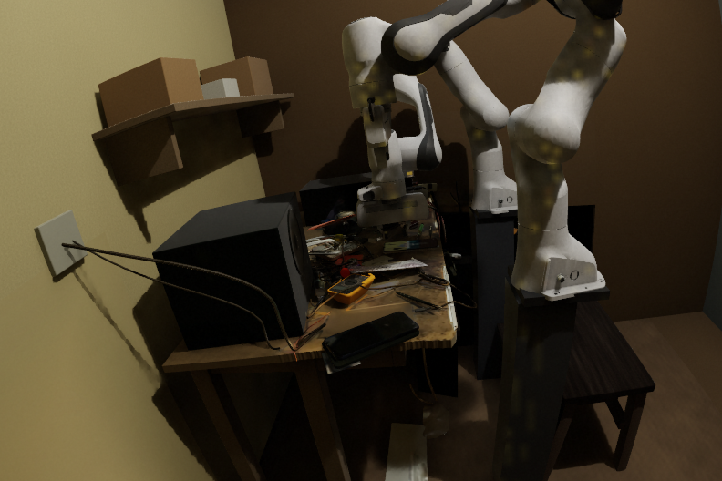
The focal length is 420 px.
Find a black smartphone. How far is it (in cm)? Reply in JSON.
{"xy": [339, 346], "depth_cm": 77.7}
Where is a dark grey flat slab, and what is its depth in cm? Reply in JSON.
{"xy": [330, 361], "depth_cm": 76.8}
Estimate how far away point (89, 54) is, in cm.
72.3
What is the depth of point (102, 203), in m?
0.806
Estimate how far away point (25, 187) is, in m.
0.591
